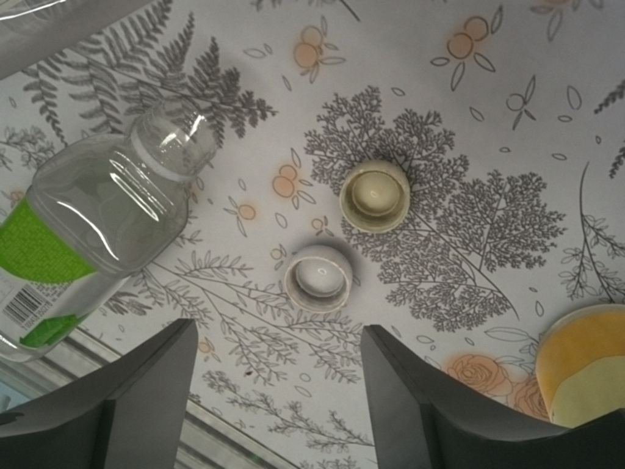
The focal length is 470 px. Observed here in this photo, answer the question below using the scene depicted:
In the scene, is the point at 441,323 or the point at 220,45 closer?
the point at 220,45

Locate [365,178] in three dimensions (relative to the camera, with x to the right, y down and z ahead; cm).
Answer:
(2.4, -2.6, 21.4)

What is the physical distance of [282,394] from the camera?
0.29 m

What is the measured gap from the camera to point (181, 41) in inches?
8.07

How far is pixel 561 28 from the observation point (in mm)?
175

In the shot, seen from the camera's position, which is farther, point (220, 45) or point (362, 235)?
point (362, 235)

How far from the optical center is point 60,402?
82mm

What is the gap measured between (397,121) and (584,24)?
75 millimetres

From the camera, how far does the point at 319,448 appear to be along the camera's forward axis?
0.30 m

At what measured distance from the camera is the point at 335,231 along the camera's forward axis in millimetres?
231

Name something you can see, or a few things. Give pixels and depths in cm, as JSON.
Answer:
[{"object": "white bottle cap", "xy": [320, 276], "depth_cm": 24.2}, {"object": "cream bottle cap", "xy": [360, 197], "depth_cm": 21.9}, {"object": "clear bottle", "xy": [64, 231], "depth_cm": 19.0}]

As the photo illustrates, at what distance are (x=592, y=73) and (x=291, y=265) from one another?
0.15 m

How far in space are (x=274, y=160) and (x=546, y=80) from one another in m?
0.12

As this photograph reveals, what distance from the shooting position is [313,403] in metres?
0.28

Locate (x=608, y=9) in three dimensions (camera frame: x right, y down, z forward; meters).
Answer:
(0.106, -0.080, 0.169)

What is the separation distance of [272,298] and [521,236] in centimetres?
12.8

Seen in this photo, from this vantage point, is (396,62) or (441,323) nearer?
(396,62)

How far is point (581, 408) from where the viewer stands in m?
0.18
